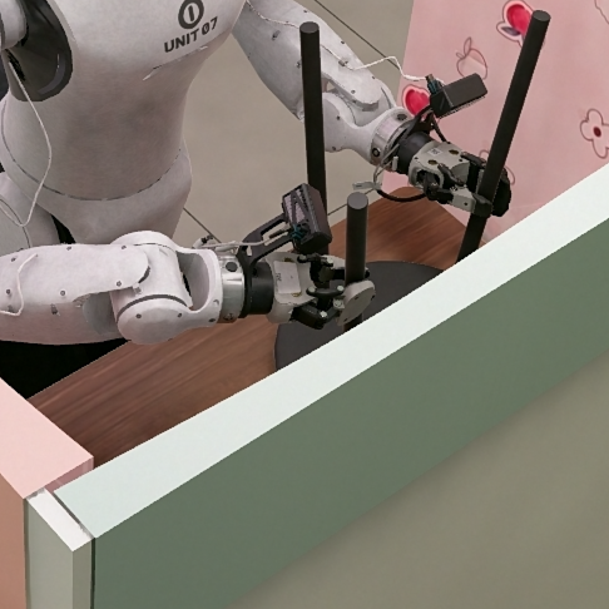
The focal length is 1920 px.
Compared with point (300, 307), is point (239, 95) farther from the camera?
yes
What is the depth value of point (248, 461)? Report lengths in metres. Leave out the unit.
1.32
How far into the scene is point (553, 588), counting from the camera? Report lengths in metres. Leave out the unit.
1.99
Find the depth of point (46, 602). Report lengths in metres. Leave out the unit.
1.32
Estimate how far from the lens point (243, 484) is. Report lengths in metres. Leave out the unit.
1.33
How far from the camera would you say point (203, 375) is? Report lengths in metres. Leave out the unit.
2.36
